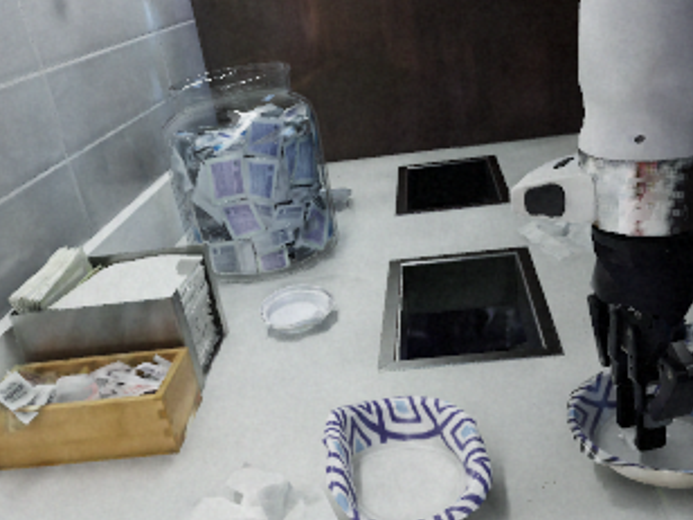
Estimate how far the steel napkin holder at pixel (x=64, y=336) lies from the point at (x=39, y=388) in the physical scene. Give it in millimetres. Tell me briefly. -> Approximately 61 millimeters.
Which would the camera see as farther away: the purple patterned paper bowl at pixel (x=415, y=471) or the point at (x=390, y=48)? Tell me briefly. -> The point at (x=390, y=48) sits farther back.
Find the depth of the napkins at pixel (x=61, y=273). Give it in millimetres. Tell me briefly. -> About 781 millimeters from the camera.
How far is the point at (x=401, y=181) from where the picture was taken in millimetres? Tell me briefly. -> Its depth is about 1324 millimeters.
Please report the distance between the lens and the steel napkin holder at pixel (x=64, y=336). Give it in millimetres. Tell me briefly. -> Somewhere near 725 millimeters.
